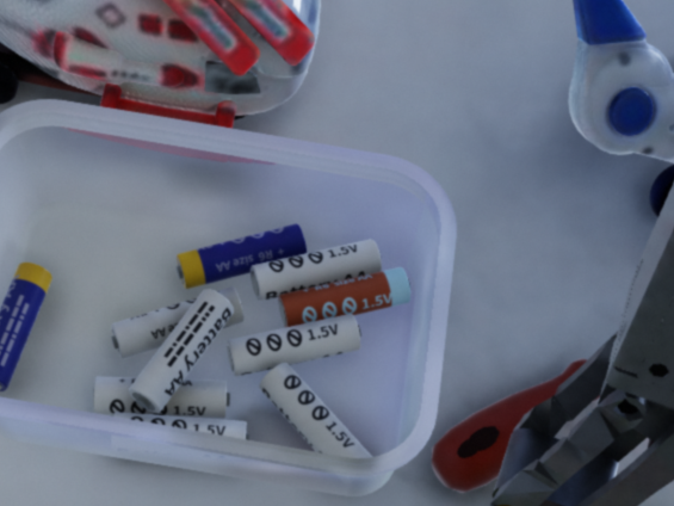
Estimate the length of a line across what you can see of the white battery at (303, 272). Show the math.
Actual size ≈ 5.1 cm
Endpoints: (251, 284), (380, 255)
Size in pixels = √((380 − 251)² + (284 − 255)²) = 132 px
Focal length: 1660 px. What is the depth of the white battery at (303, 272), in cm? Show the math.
Distance from the camera = focal length × actual size ÷ size in pixels = 1660 × 5.1 ÷ 132 = 64.1 cm
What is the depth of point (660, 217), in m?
0.399
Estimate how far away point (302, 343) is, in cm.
61.8
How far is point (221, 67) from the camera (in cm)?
62.0
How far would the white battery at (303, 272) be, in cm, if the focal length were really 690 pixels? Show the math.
Distance from the camera = focal length × actual size ÷ size in pixels = 690 × 5.1 ÷ 132 = 26.7 cm
